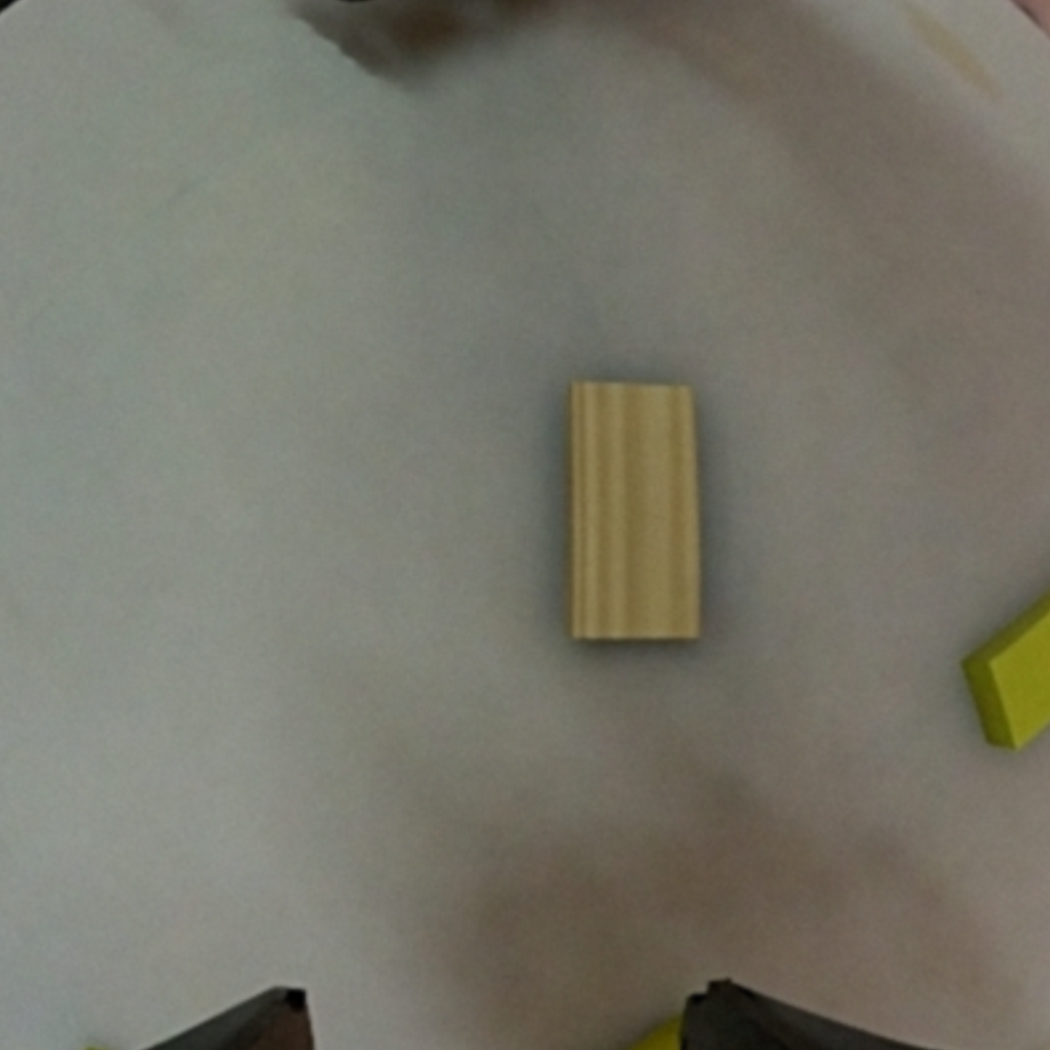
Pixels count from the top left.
**Longest side of the striped wooden block seen at x=612, y=423 — how long?**
I'd say 59 millimetres.

**Please work out how wide the striped wooden block seen at x=612, y=423 is.**
I'd put it at 31 millimetres.

**Give the depth of the striped wooden block seen at x=612, y=423 relative to the camera.**
I'd say 160 millimetres.

